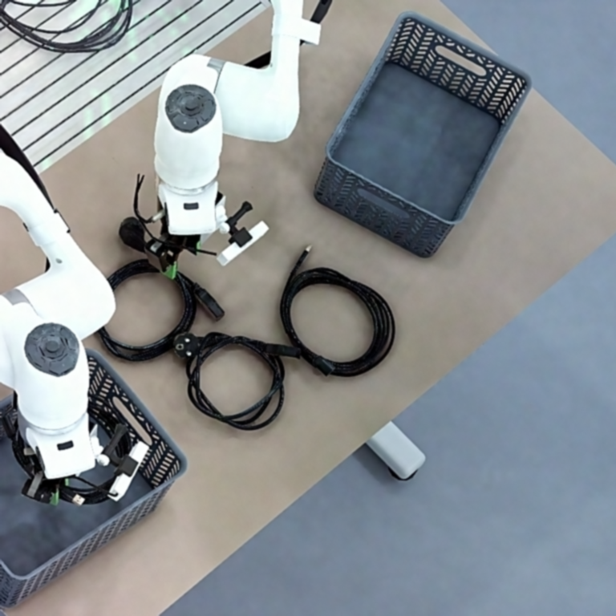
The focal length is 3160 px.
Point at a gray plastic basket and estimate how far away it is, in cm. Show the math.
Pixel: (400, 172)
Edge pixels: (368, 230), (470, 40)
Apparent span = sqrt((470 - 368)^2 + (230 - 40)^2) = 216 px
Actual span ≈ 32.6 cm
Depth = focal length * actual span / apparent span = 3160 * 32.6 / 216 = 476.9 cm
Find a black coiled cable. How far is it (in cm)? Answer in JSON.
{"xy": [289, 289], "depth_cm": 454.4}
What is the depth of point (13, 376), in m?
3.933
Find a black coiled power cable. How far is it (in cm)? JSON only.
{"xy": [184, 349], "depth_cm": 443.7}
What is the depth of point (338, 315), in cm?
456.8
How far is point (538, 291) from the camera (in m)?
4.679
